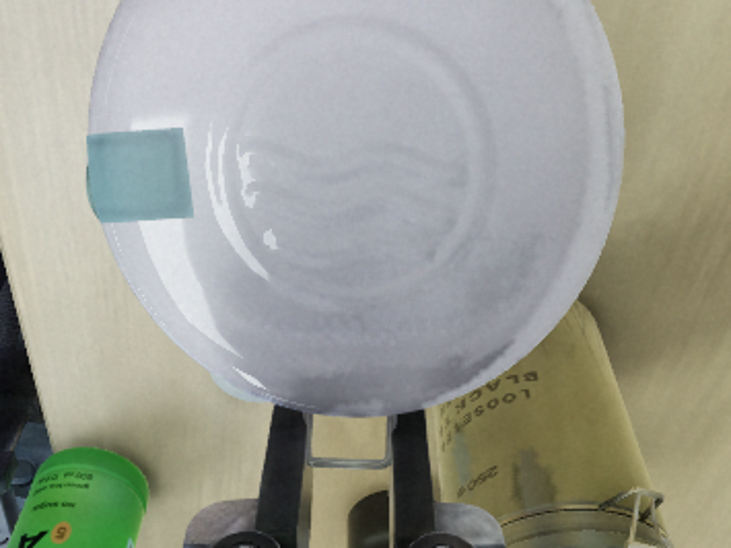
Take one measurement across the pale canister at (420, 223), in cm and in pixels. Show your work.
True size ≈ 8.9 cm
Edge pixels: (100, 223), (611, 223)
Size in pixels = 611 − 100 = 511 px
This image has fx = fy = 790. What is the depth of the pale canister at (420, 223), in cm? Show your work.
Depth = focal length × true size / size in pixels = 790 × 8.9 / 511 = 13.8 cm
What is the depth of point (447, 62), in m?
0.129
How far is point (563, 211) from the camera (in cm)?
13.5
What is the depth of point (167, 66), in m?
0.131
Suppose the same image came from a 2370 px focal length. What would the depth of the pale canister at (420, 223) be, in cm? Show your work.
Depth = focal length × true size / size in pixels = 2370 × 8.9 / 511 = 41.3 cm
